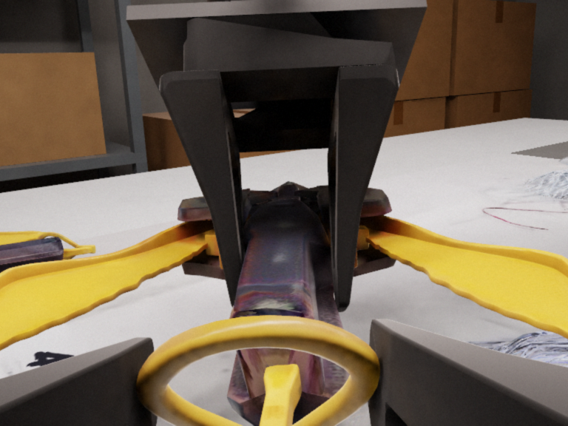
[request] What's the z-distance of point (155, 395) from the camera?
[reply] 0.075 m
[request] What's the z-distance of point (558, 149) from the camera?
[reply] 1.050 m
[request] What's the z-distance of point (259, 134) from the camera?
[reply] 0.222 m
